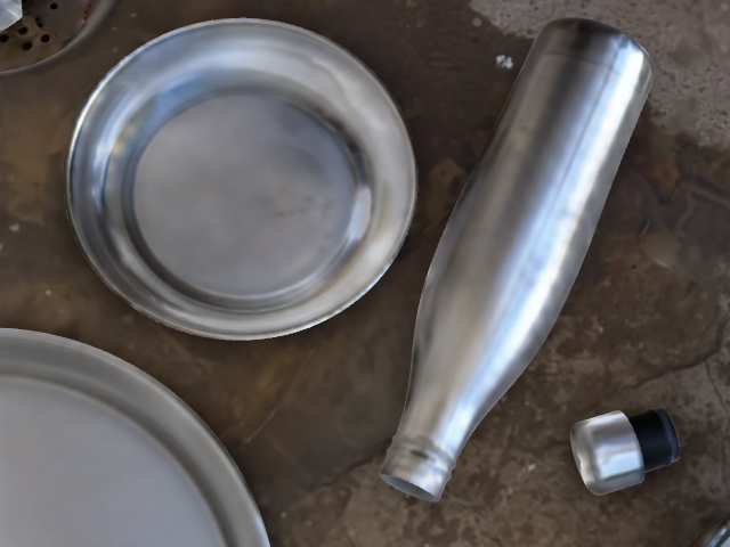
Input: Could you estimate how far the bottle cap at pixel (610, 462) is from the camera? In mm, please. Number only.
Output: 684
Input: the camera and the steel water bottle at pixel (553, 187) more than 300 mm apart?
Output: yes
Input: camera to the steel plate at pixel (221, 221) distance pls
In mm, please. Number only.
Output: 750
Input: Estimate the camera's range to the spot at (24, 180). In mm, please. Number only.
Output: 756
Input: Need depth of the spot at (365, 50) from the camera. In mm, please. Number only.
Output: 789
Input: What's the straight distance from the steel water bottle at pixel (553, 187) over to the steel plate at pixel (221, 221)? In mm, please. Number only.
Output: 175
